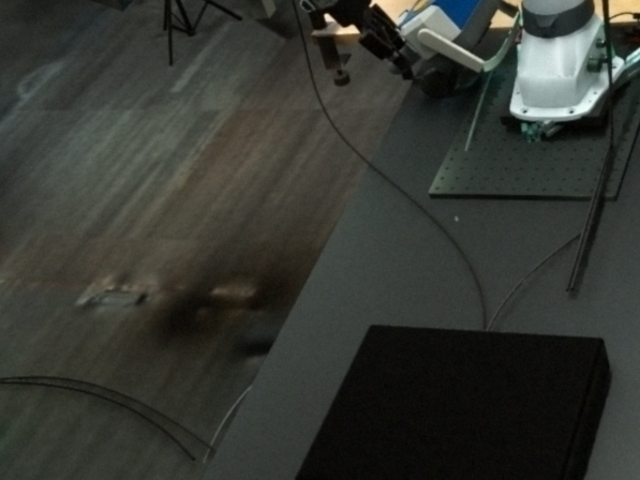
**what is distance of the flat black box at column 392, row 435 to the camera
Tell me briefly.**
Maybe 1.61 m.

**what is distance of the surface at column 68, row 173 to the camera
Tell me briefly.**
Maybe 3.98 m.

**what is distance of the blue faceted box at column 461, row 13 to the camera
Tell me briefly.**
Maybe 2.11 m.

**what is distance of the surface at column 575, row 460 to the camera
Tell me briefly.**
Maybe 1.53 m.

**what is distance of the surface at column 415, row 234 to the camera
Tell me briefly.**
Maybe 2.00 m.

